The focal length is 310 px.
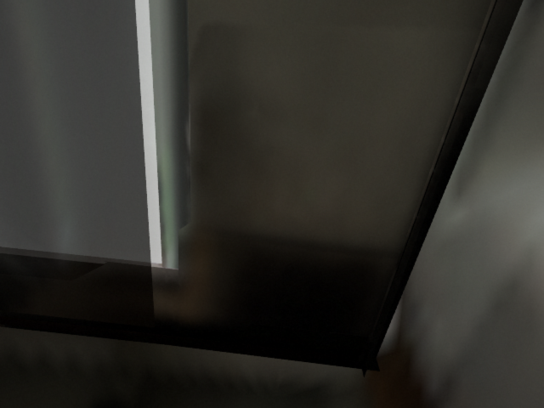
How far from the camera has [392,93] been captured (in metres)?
1.157

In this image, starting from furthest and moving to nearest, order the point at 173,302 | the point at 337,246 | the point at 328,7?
1. the point at 173,302
2. the point at 337,246
3. the point at 328,7

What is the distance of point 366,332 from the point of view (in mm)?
1722

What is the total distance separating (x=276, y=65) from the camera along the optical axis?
3.704 feet

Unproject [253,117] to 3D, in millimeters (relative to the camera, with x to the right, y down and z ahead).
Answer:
(-72, -339, 1215)

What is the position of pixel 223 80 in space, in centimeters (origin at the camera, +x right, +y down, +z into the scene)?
(-18.0, -46.4, 115.9)

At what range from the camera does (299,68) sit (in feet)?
3.711

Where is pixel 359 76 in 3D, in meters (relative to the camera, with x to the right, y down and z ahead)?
(0.320, -0.467, 1.136)

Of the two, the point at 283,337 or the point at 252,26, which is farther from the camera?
the point at 283,337

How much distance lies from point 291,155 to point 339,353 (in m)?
1.224

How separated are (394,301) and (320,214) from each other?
0.665 metres

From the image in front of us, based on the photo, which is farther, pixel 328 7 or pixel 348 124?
pixel 348 124

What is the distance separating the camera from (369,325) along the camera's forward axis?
1.698m

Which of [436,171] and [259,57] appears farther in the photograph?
[436,171]

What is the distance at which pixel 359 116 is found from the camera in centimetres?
119.8

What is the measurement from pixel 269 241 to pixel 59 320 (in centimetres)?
130.1

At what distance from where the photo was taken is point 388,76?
1131 mm

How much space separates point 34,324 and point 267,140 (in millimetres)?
1665

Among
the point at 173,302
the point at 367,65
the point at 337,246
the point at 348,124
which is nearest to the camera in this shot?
the point at 367,65

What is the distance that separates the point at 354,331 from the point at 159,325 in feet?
3.567

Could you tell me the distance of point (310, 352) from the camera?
178.8 centimetres

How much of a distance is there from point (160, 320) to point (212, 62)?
1366mm

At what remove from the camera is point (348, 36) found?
1.081 meters
